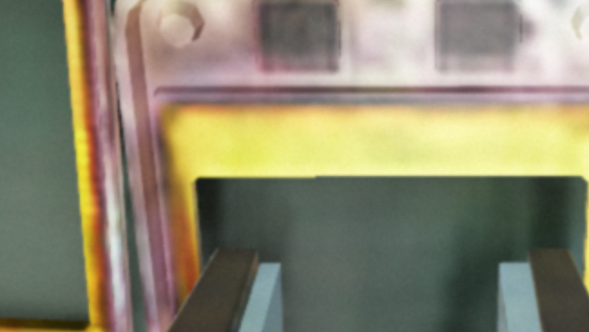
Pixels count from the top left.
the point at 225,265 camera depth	13.6 cm
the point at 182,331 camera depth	12.2 cm
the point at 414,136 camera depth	13.0 cm
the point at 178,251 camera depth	13.8 cm
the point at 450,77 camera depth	12.6 cm
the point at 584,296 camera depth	12.5 cm
